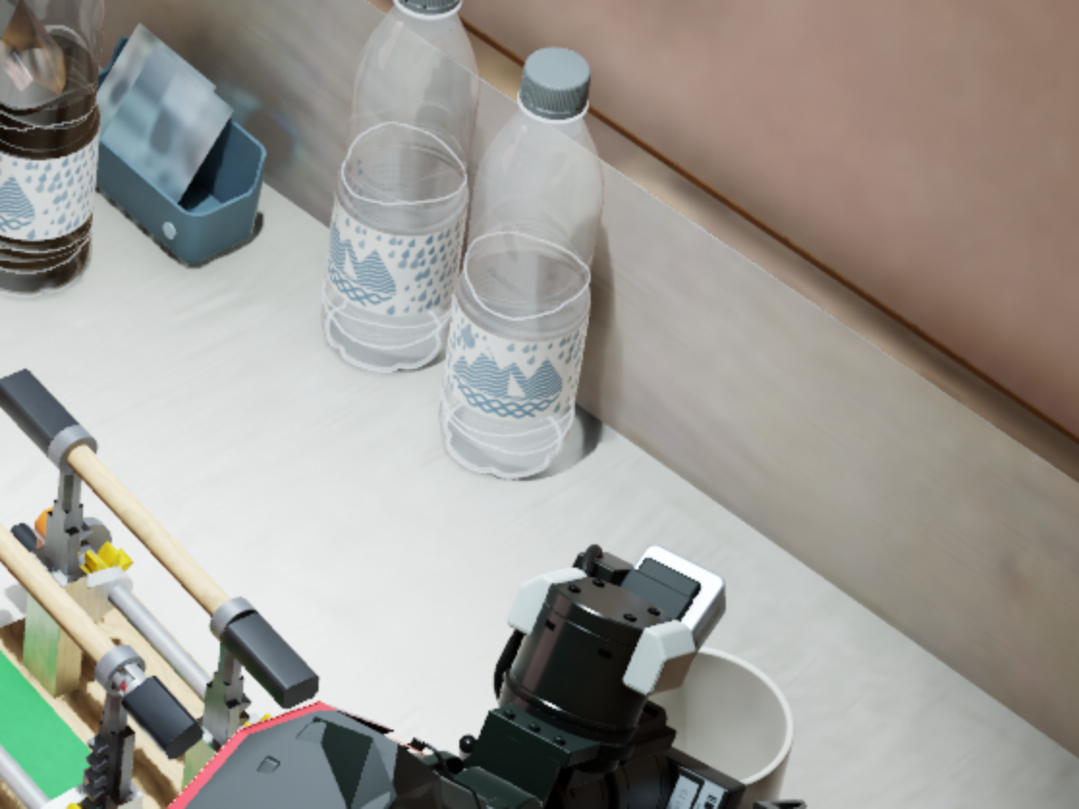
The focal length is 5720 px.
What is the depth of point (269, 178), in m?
2.87
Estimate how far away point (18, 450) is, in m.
2.73
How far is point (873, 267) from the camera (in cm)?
260.8
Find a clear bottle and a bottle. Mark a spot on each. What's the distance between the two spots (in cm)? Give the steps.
Clear bottle: at (387, 161), depth ~ 268.9 cm
Bottle: at (18, 213), depth ~ 275.9 cm
Gap across the image ~ 17.6 cm
Depth gap = 275.9 - 268.9 = 7.0 cm
Total distance = sqrt(gap across the image**2 + depth gap**2) = sqrt(17.6**2 + 7.0**2) = 18.9 cm
